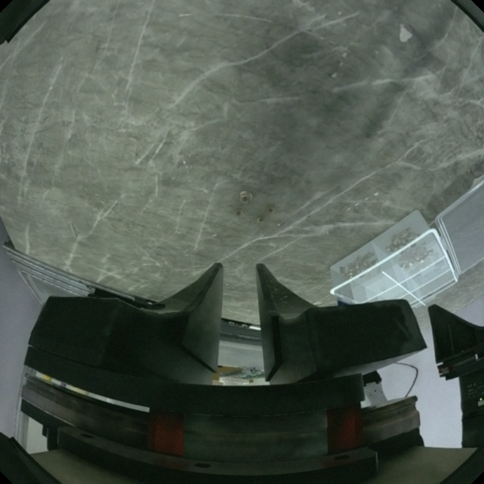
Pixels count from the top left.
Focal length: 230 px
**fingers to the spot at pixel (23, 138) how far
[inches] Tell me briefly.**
8.7 in away.

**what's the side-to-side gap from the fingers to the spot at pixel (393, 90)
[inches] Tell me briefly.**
4.0 in right or so.

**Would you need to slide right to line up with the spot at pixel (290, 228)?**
yep

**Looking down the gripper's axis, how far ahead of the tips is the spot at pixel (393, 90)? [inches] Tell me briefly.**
2.6 in more.

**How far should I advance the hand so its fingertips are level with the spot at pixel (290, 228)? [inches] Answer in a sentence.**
The spot at pixel (290, 228) is 2.6 in ahead.

